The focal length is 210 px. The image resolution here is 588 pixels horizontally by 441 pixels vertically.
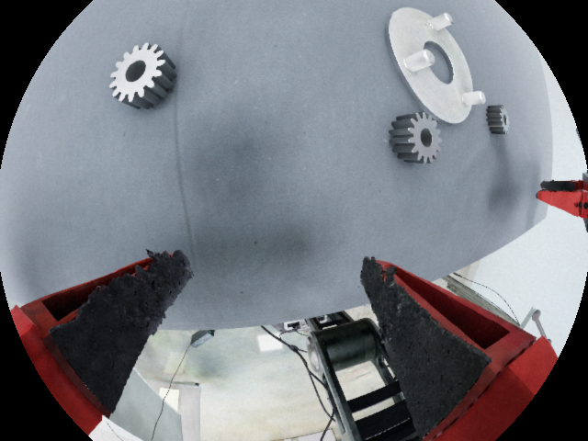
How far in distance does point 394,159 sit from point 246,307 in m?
0.179

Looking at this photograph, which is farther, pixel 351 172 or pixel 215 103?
pixel 351 172

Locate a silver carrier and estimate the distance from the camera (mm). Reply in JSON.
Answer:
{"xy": [401, 45], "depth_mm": 117}

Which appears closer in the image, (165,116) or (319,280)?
(165,116)

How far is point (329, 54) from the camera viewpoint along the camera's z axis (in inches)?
4.67

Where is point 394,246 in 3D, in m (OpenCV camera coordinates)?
(0.097, 0.025, 0.180)

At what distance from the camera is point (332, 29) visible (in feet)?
0.366

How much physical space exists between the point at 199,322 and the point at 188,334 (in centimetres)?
142.6

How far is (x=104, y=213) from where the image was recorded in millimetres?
114

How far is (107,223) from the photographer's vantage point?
117 mm

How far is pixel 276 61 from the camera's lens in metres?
0.114

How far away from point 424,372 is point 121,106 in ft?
0.664

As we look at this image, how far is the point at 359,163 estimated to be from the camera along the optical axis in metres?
0.149

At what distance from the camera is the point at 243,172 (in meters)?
0.133

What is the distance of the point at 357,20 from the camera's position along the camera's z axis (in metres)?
0.111

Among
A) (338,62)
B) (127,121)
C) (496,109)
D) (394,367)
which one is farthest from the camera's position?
(496,109)

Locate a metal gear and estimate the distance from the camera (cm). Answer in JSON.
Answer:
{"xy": [153, 73], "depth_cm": 7.8}

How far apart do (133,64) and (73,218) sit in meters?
0.138

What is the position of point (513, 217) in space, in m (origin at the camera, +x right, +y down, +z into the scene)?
(0.460, -0.007, 0.254)
